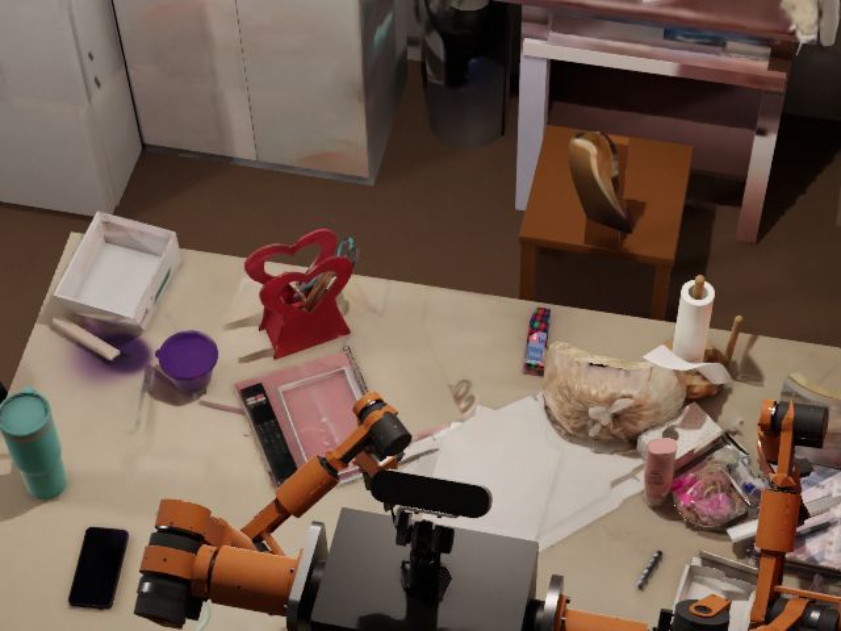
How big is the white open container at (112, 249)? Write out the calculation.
Real size ≈ 21.5 cm
Opposite edges: (96, 319), (146, 223)
Size in pixels = √((146 - 96)² + (319 - 223)²) = 108 px
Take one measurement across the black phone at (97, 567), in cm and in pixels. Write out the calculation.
Real size ≈ 8.1 cm
Opposite edges: (77, 562), (120, 573)
Size in pixels = √((120 - 77)² + (573 - 562)²) = 44 px
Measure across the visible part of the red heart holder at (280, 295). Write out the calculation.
Real size ≈ 16.8 cm
Opposite edges: (264, 304), (349, 278)
Size in pixels = √((349 - 264)² + (304 - 278)²) = 89 px
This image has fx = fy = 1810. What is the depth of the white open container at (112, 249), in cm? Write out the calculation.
Distance from the camera = focal length × real size / size in pixels = 1810 × 21.5 / 108 = 360.3 cm
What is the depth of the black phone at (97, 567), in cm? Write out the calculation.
Distance from the camera = focal length × real size / size in pixels = 1810 × 8.1 / 44 = 333.2 cm
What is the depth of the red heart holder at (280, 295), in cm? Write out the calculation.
Distance from the camera = focal length × real size / size in pixels = 1810 × 16.8 / 89 = 341.7 cm
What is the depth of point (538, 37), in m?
4.21
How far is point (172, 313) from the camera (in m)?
3.56
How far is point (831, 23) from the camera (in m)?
3.94
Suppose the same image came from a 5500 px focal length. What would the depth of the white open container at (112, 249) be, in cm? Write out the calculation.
Distance from the camera = focal length × real size / size in pixels = 5500 × 21.5 / 108 = 1094.9 cm
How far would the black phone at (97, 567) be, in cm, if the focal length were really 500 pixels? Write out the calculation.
Distance from the camera = focal length × real size / size in pixels = 500 × 8.1 / 44 = 92.0 cm
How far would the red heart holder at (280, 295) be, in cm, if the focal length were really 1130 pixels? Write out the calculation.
Distance from the camera = focal length × real size / size in pixels = 1130 × 16.8 / 89 = 213.3 cm
